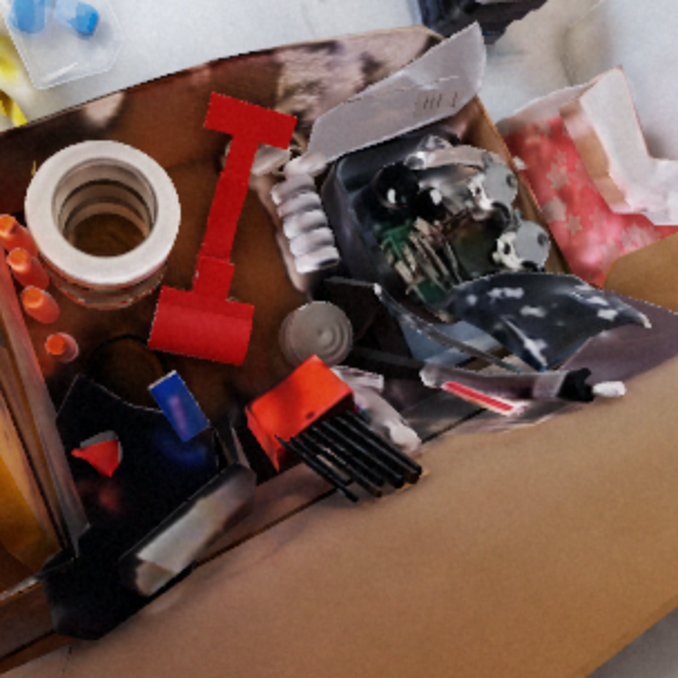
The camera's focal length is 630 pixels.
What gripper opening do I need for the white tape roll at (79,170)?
About 7.7 centimeters.
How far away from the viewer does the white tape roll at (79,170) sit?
About 32.5 centimeters.
